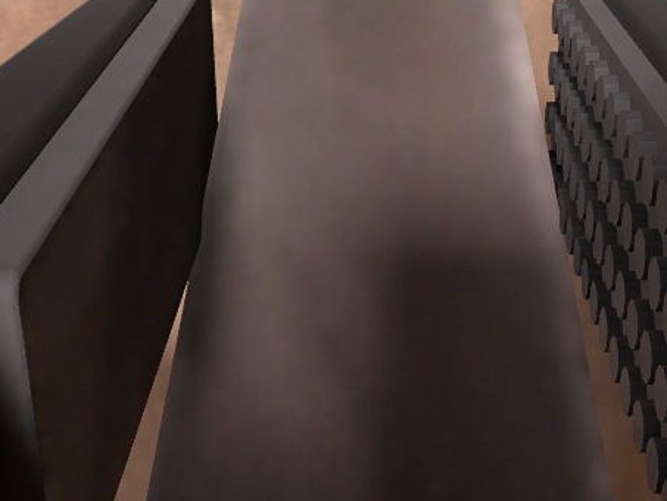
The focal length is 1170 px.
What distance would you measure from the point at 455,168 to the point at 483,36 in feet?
0.043

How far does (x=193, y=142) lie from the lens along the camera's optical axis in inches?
3.84

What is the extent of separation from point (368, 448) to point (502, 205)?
2.4 centimetres

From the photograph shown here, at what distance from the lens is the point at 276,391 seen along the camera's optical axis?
98mm

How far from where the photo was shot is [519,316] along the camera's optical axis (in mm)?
99

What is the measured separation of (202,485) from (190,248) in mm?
19

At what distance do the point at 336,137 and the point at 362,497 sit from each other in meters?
0.031

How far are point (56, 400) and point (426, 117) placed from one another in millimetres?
56

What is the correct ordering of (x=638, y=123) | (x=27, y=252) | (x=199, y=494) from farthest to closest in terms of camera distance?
(x=199, y=494)
(x=638, y=123)
(x=27, y=252)

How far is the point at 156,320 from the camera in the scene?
82 millimetres

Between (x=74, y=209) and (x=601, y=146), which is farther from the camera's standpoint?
(x=601, y=146)

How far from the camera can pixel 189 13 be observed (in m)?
0.095

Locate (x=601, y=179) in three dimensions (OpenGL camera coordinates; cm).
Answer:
(1.9, 0.5, -8.2)

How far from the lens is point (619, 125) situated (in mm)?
76

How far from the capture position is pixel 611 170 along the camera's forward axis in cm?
7.9

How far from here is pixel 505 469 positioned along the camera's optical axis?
0.096m

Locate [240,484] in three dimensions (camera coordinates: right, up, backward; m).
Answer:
(-0.008, -0.019, -0.096)

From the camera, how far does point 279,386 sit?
0.322 ft

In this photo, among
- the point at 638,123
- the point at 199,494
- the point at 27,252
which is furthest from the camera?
the point at 199,494

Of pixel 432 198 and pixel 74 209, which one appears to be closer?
pixel 74 209

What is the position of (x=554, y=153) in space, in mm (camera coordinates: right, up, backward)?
(21, 9, -109)

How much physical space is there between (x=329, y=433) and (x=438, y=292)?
15 mm

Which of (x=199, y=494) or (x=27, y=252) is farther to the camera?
(x=199, y=494)
